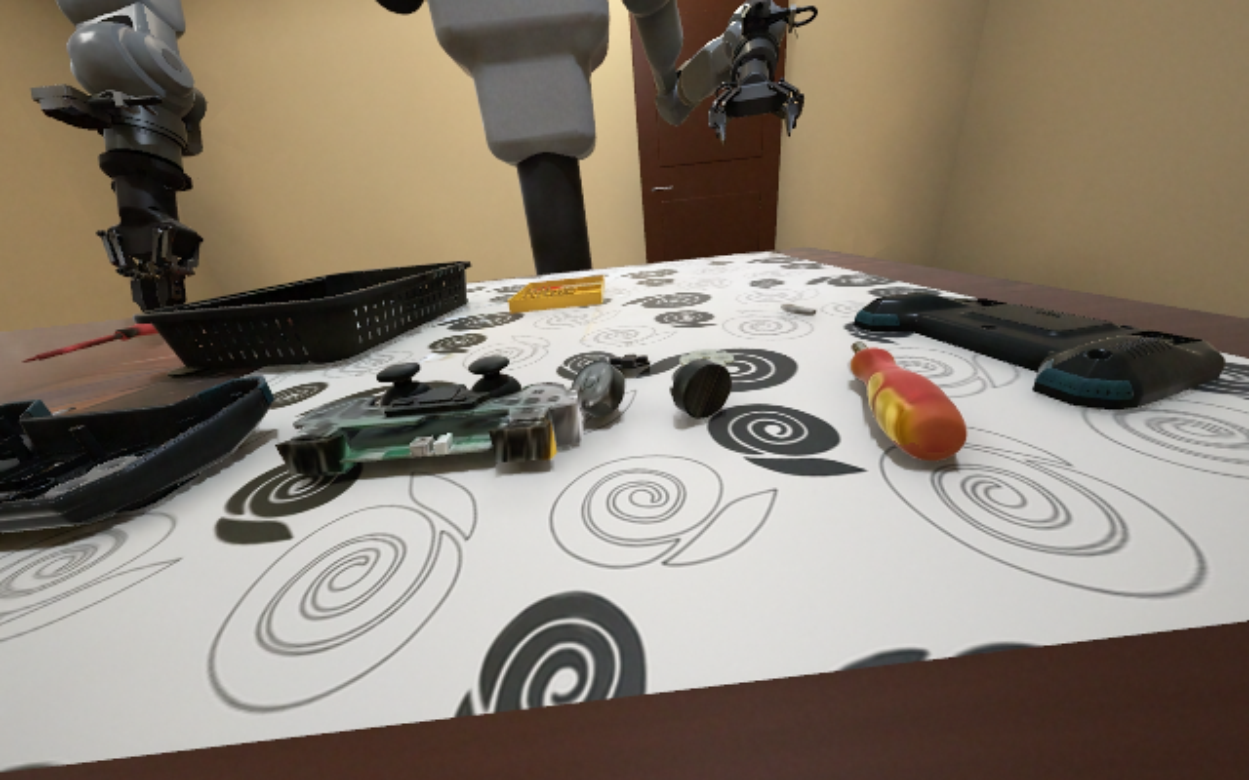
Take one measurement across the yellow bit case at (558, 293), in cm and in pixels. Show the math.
Real size ≈ 12.5 cm
Edge pixels: (509, 299), (604, 289)
Size in the image = sqrt((604 - 509)^2 + (299 - 289)^2) = 96 px
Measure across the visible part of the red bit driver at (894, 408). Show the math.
Real size ≈ 2.4 cm
Edge pixels: (878, 425), (924, 378)
Size in the image = sqrt((924 - 878)^2 + (425 - 378)^2) = 66 px
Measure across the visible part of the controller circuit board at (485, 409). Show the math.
Real size ≈ 14.8 cm
Edge pixels: (293, 424), (622, 399)
Size in the image = sqrt((622 - 293)^2 + (424 - 399)^2) = 330 px
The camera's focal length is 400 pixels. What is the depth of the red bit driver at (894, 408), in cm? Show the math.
Depth = focal length * real size / size in the image = 400 * 2.4 / 66 = 14.5 cm
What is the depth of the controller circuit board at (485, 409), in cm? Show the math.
Depth = focal length * real size / size in the image = 400 * 14.8 / 330 = 17.9 cm
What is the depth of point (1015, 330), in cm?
22.1
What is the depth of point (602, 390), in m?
0.186
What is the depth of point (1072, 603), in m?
0.093
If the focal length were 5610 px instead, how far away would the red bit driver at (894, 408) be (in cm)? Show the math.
Depth = focal length * real size / size in the image = 5610 * 2.4 / 66 = 204.0 cm
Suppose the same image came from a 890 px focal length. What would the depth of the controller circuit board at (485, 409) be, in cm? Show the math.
Depth = focal length * real size / size in the image = 890 * 14.8 / 330 = 39.9 cm
